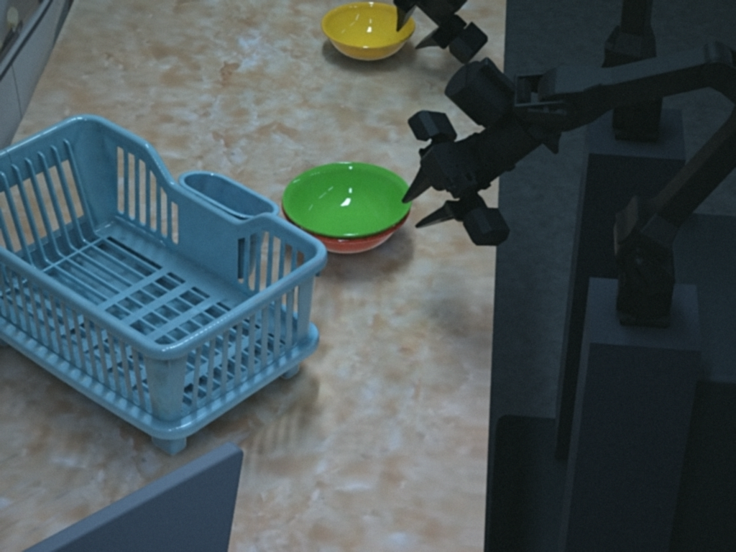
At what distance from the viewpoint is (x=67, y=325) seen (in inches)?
84.27

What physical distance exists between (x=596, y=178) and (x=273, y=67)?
1.755 feet

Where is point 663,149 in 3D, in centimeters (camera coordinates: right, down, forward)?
(43.1, -18.4, 272.1)

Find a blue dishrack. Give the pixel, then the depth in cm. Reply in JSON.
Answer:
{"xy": [113, 331], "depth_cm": 204.7}

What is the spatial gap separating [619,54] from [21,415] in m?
1.016

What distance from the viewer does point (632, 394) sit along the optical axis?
2.395 meters

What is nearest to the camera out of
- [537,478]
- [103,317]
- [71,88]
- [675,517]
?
[103,317]

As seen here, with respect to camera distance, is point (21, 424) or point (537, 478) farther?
point (537, 478)

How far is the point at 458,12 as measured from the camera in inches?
119.56

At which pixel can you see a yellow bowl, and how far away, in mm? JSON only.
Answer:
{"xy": [368, 42], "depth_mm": 2934}

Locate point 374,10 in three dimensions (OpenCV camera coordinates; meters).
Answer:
(0.010, -0.422, 2.957)

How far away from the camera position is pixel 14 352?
7.561ft

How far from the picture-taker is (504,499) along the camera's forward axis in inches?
117.54

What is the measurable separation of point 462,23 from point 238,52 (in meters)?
0.360

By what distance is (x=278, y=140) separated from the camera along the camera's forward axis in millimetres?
2713

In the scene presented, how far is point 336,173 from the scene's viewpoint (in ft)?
8.328

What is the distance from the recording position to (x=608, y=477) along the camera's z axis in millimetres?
2483

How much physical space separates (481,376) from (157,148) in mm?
671

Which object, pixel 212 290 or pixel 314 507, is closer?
pixel 314 507
